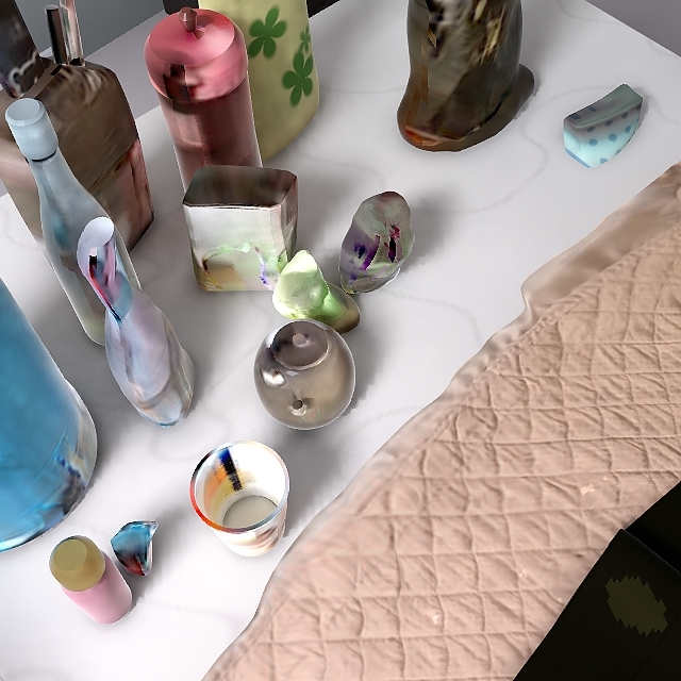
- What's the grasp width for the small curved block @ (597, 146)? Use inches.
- about 2 inches
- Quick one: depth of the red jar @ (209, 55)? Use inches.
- about 30 inches
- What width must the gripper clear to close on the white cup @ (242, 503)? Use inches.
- about 3 inches
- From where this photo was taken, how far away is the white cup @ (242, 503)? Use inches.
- about 29 inches
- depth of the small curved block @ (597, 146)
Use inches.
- about 37 inches
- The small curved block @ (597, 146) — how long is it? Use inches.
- about 3 inches
